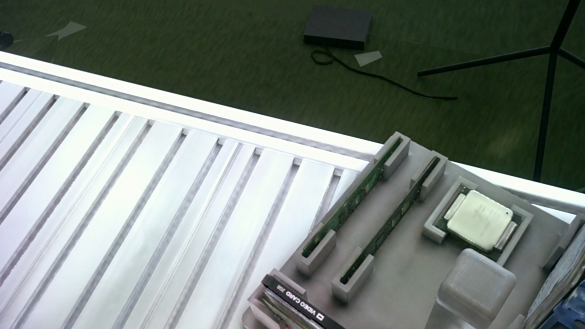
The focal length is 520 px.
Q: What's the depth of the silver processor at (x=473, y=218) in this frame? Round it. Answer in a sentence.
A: That's 16 in.
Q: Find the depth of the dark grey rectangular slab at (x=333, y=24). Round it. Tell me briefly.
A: Around 68 in.
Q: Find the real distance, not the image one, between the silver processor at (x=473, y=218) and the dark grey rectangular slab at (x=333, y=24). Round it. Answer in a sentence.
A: It comes to 56 in.
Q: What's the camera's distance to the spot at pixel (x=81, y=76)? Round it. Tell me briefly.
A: Close to 23 in.
